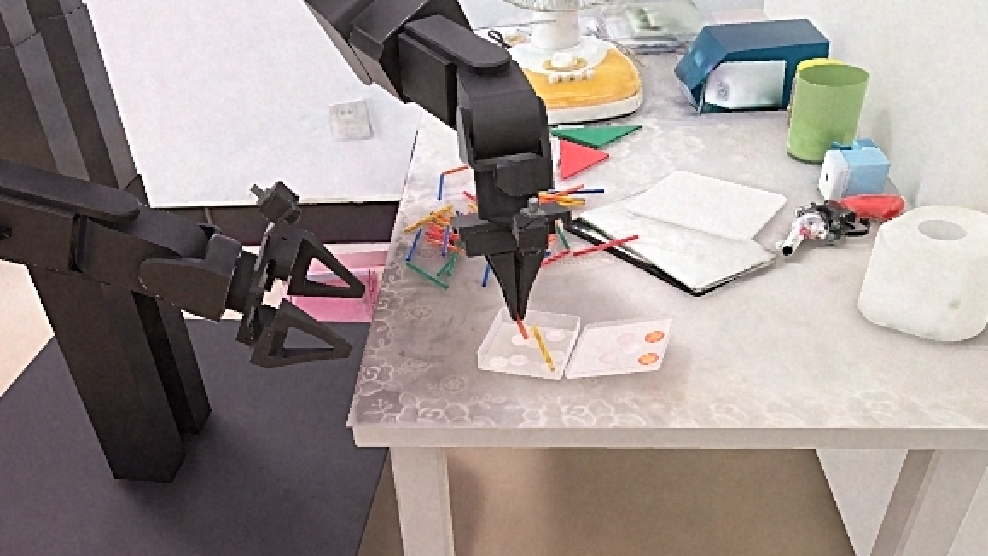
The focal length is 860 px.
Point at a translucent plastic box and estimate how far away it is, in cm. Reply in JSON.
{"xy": [524, 359], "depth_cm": 84.9}
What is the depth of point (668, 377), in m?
0.804
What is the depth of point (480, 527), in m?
1.308
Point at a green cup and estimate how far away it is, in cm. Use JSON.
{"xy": [842, 101], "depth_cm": 104.7}
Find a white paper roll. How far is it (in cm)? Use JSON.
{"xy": [910, 260], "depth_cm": 78.1}
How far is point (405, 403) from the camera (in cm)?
81.6
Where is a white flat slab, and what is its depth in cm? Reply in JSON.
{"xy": [671, 244], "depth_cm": 96.8}
